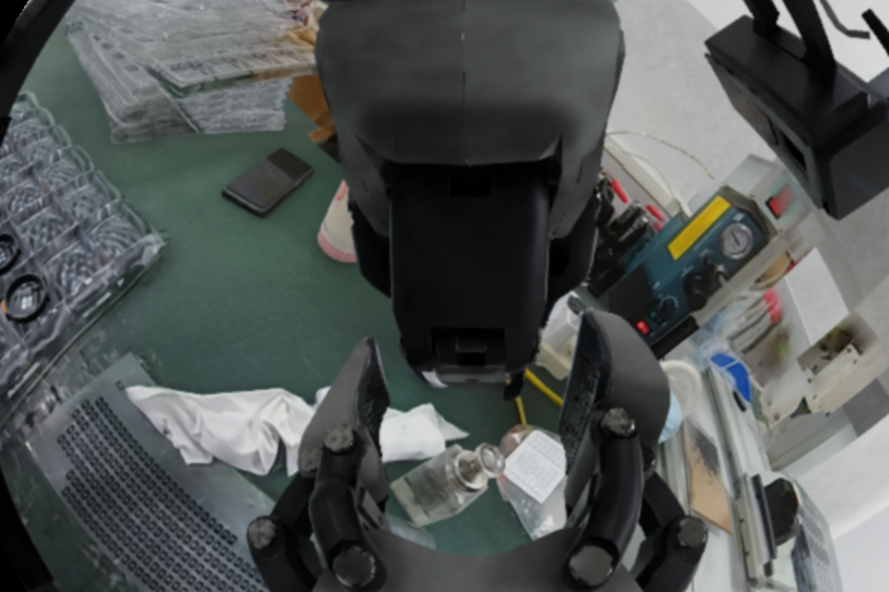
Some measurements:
Which of the two, pixel [225, 451] or pixel [117, 204], is closer to the fingers of the gripper?
Pixel [225, 451].
Hey, is the white cloth near [228, 432] within 20 inches of your fingertips right now? Reply YES or NO.
YES.
From the tips of the fingers, how far is it to pixel [729, 48]? A rough figure will do.
5 inches.
